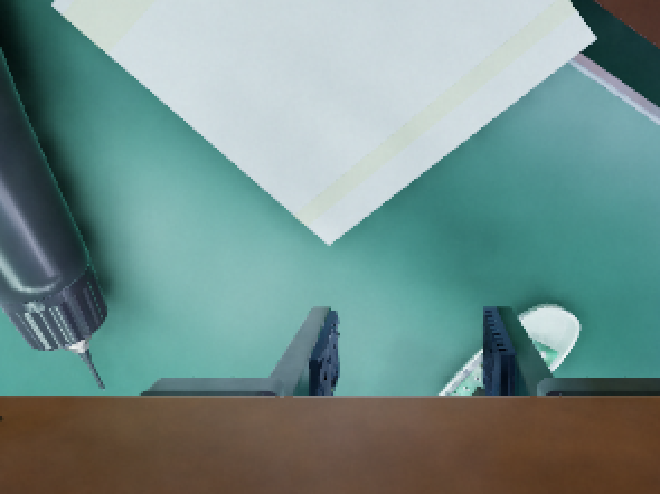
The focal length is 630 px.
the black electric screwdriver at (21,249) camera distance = 9.0 inches
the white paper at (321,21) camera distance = 8.0 inches
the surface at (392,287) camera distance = 10.4 inches
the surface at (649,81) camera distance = 37.0 inches
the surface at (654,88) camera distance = 37.2 inches
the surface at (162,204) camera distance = 10.0 inches
